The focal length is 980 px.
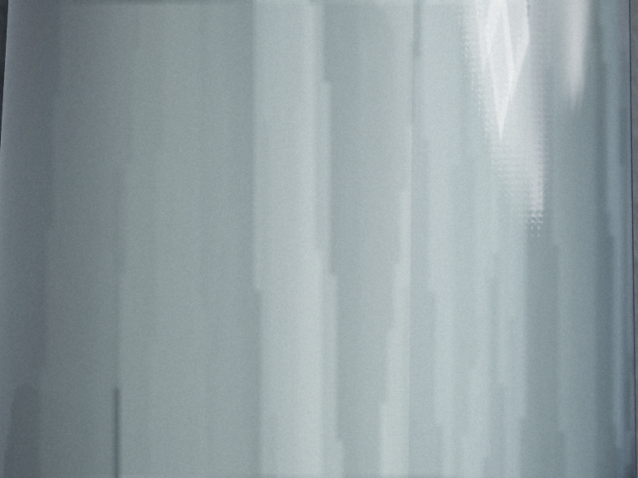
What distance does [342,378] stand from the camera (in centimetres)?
7.4

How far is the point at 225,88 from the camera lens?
3.05 inches

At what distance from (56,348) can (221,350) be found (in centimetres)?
1.6

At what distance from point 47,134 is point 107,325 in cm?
1.9

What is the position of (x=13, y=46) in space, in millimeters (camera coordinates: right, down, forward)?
(-30, -19, 94)

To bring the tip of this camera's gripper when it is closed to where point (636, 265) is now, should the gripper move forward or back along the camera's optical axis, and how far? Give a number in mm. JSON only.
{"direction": "forward", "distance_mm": 83}

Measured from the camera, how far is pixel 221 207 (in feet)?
0.251

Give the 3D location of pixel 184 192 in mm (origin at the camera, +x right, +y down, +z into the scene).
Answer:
(-11, -4, 77)

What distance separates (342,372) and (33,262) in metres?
0.030

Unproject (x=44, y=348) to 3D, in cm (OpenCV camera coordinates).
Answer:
(-2.3, 0.9, 8.3)

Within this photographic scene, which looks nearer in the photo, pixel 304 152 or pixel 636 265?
pixel 304 152

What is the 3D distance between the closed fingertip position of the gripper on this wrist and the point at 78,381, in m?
0.028

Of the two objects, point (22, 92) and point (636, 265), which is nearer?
point (22, 92)

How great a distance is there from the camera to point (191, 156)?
0.078 metres

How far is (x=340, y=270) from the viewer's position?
75 mm

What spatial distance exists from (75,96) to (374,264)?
1.18 inches

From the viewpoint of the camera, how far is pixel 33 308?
85 millimetres

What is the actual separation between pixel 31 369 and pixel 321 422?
0.089 ft

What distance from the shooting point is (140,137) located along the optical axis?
7.9 cm

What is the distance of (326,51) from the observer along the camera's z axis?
77mm

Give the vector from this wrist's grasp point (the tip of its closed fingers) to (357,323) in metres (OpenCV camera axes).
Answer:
(0.002, -0.014, -0.021)

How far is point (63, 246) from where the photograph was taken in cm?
8.3

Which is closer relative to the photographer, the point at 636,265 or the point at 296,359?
the point at 296,359
